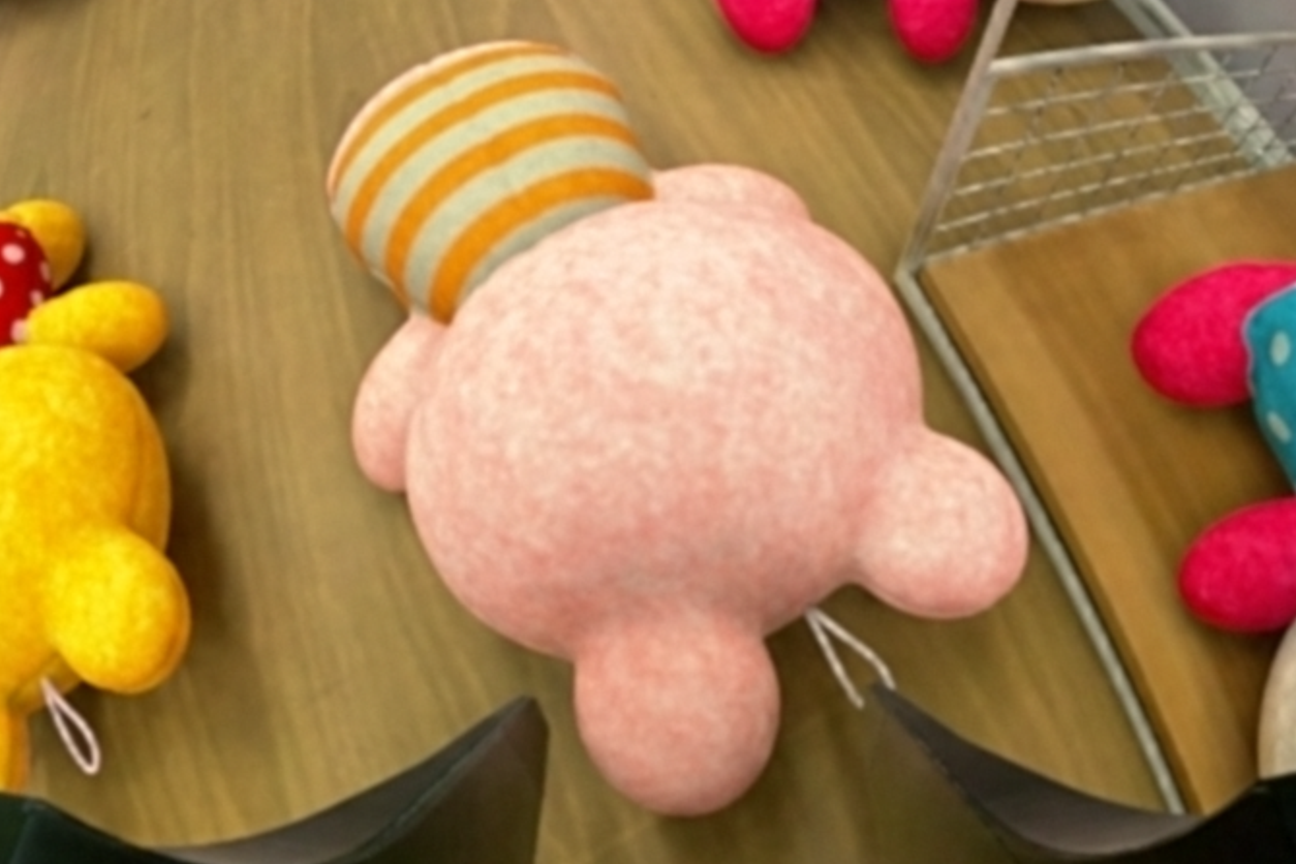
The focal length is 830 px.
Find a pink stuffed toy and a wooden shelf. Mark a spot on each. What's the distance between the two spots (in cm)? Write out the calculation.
Pink stuffed toy: pixel (547, 415), depth ≈ 13.0 cm
Wooden shelf: pixel (1126, 483), depth ≈ 19.4 cm
Gap across the image ≈ 13.1 cm
Depth gap = 19.4 − 13.0 = 6.4 cm
Straight-line distance = √(gap across the image² + depth gap²) = √(13.1² + 6.4²) = 14.6 cm
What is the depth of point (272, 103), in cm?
25.1
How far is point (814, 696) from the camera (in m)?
0.20
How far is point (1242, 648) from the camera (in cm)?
18.3
